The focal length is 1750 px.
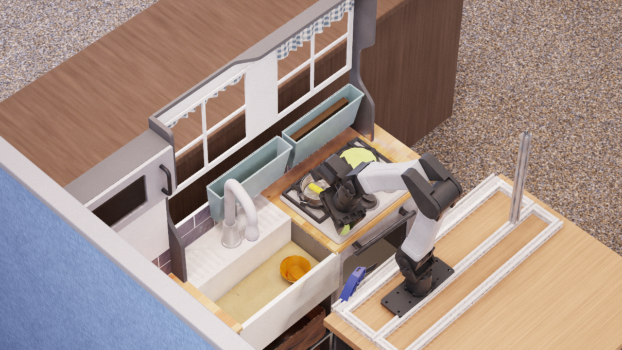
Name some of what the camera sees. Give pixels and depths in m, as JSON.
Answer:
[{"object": "tap spout", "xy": [252, 216], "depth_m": 4.134}, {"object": "microwave door", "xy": [118, 216], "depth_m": 3.908}]

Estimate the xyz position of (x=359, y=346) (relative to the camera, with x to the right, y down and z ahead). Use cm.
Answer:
(11.5, 40.7, 415.5)

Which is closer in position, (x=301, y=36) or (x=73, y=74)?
(x=301, y=36)

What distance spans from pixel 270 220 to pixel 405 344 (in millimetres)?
500

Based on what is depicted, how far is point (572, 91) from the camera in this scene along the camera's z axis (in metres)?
5.457

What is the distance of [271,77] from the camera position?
13.789ft

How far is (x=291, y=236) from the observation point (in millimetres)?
4470

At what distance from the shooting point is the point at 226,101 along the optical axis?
447.7cm

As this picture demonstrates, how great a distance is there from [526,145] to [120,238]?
1.228 meters

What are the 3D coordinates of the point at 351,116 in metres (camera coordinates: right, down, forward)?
(0.105, -0.151, 4.523)

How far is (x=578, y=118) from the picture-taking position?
5.382 m

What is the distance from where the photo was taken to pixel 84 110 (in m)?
4.451

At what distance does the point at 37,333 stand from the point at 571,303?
129.3cm

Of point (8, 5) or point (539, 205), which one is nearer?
point (539, 205)

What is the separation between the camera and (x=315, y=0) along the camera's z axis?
4.731 metres

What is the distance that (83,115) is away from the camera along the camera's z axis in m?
4.440

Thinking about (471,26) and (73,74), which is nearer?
(73,74)

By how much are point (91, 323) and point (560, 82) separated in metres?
2.341
